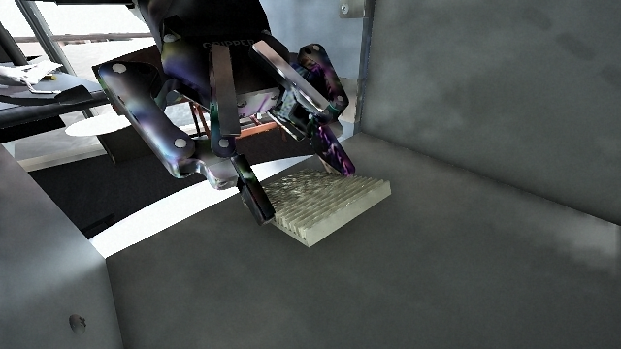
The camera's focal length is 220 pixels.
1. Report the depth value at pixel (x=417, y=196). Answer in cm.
About 16.3 centimetres from the camera.
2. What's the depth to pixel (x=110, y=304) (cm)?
It's 10.0 centimetres away.
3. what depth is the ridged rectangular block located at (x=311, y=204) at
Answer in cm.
That's 11.5 centimetres.
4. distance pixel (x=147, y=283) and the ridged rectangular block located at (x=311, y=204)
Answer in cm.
About 9.2 centimetres, straight-line.
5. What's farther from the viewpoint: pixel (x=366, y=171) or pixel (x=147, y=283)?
It's pixel (x=366, y=171).
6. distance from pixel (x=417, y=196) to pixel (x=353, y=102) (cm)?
Roughly 12.0 centimetres.
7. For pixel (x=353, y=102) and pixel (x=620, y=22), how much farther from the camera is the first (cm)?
It's 12.3 centimetres deeper.
